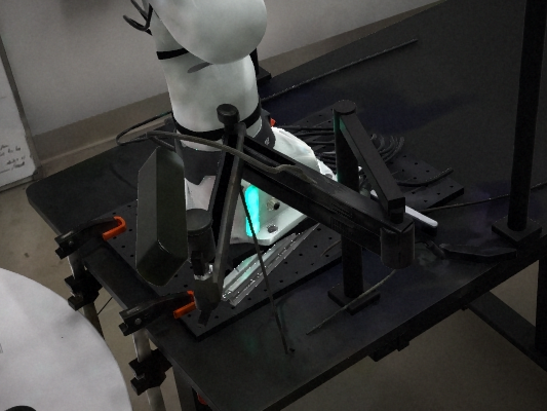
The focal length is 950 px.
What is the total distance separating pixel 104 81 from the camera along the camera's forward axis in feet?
9.652

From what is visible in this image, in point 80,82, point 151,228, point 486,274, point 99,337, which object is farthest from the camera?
point 80,82

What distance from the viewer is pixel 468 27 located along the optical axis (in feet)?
5.779

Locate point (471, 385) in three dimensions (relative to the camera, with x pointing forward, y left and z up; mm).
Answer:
(2141, -449, -408)

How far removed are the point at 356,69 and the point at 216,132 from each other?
578 millimetres

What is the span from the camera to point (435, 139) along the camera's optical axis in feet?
4.877

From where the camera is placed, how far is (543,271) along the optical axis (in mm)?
1971

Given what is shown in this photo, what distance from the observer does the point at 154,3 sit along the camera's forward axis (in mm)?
1033

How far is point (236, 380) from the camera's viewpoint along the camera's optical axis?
44.48 inches

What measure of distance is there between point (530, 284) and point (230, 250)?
4.395ft

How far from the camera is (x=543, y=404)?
6.832 feet

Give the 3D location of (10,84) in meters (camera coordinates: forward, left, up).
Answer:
(2.743, 0.758, 0.348)

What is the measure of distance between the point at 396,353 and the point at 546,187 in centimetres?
95.1

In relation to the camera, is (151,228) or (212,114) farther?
(212,114)

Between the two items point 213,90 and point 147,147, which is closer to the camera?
point 213,90

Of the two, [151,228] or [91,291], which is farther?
[91,291]

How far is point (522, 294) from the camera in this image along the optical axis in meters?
2.350

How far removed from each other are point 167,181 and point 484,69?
3.159 ft

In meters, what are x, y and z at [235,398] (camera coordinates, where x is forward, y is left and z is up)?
(1.109, 0.044, -0.225)

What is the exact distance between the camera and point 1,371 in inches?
51.60

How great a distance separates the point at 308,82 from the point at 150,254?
0.960 m

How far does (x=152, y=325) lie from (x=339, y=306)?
241mm

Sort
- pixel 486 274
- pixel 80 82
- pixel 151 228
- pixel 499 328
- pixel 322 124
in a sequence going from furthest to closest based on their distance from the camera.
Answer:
pixel 80 82 > pixel 499 328 > pixel 322 124 > pixel 486 274 > pixel 151 228
